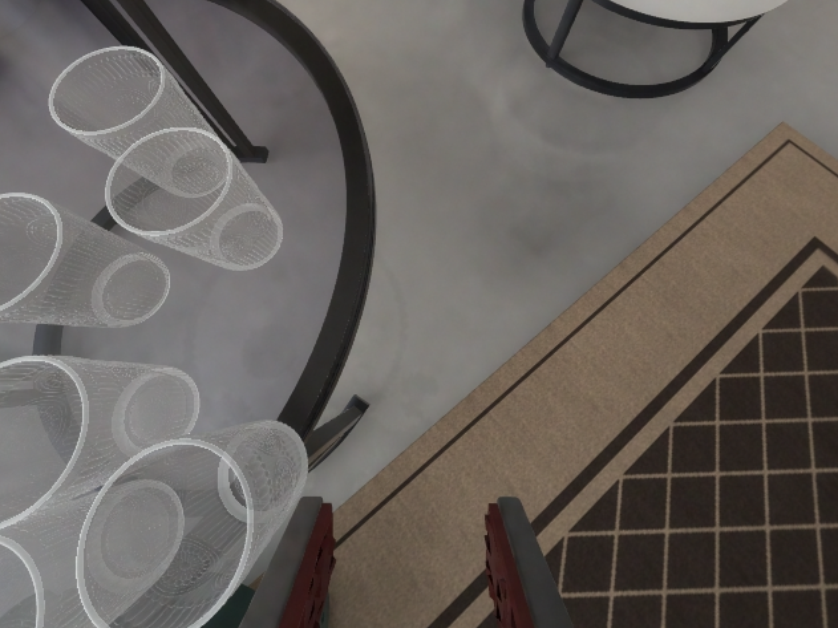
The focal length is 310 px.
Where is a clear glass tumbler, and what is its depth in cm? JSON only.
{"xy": [175, 515], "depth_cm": 18.8}
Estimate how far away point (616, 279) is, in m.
0.723
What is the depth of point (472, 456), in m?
0.620
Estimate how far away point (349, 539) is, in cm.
58.1
